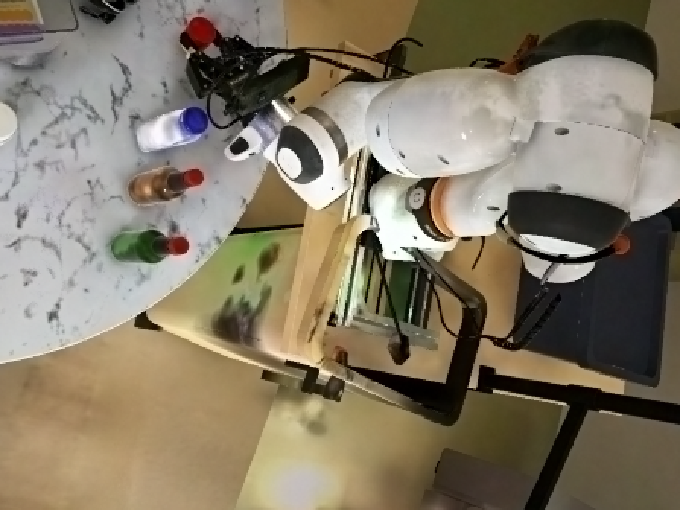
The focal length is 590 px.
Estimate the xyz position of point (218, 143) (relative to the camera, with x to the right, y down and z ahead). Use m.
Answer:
(-0.209, -0.191, 1.007)

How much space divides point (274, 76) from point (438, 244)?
1.431 feet

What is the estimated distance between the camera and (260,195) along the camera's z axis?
75.94 inches

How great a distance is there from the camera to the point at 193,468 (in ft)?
5.799

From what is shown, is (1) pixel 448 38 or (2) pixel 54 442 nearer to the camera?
(2) pixel 54 442

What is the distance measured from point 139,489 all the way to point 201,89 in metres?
1.236

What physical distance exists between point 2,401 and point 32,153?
0.886 meters

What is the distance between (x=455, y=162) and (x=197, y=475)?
4.973ft

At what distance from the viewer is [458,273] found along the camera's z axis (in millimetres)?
1322

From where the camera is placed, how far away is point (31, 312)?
807 mm

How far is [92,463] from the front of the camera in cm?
156.8

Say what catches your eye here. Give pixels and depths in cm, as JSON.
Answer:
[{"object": "green bottle", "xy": [137, 251], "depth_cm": 81.1}]

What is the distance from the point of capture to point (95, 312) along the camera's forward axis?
0.866 meters

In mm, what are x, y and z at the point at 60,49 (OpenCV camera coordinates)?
(-402, -296, 833)

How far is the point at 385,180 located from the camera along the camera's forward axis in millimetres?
1103

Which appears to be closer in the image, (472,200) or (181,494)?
(472,200)

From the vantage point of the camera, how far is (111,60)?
88.3 centimetres

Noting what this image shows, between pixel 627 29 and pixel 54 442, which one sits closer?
pixel 627 29
